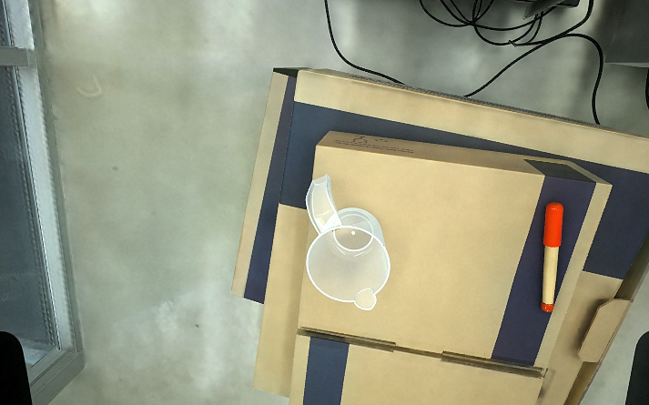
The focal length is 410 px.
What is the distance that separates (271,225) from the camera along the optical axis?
0.908m

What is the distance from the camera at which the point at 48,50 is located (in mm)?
1219

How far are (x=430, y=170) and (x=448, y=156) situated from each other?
38mm

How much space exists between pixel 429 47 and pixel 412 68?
0.209 ft

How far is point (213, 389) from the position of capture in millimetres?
1559

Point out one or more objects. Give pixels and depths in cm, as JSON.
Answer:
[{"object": "clear plastic cup", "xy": [342, 275], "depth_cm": 45.3}, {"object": "marker", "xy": [551, 288], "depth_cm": 45.4}]

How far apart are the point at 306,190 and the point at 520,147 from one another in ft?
0.962

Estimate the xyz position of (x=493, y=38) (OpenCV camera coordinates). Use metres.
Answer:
(0.424, -0.410, 1.018)

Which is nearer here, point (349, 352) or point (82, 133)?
point (349, 352)

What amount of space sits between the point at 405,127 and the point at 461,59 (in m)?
0.622

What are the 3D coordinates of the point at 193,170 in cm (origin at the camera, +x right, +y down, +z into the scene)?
(-40.8, -9.9, 127.0)

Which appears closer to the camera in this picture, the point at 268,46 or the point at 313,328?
the point at 313,328

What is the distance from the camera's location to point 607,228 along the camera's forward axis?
1.783 ft

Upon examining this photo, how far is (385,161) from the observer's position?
1.471 feet

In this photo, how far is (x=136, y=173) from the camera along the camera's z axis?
130.6 cm

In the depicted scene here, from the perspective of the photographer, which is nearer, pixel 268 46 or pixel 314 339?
pixel 314 339

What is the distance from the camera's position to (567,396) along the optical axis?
24.87 inches

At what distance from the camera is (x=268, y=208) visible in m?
0.897
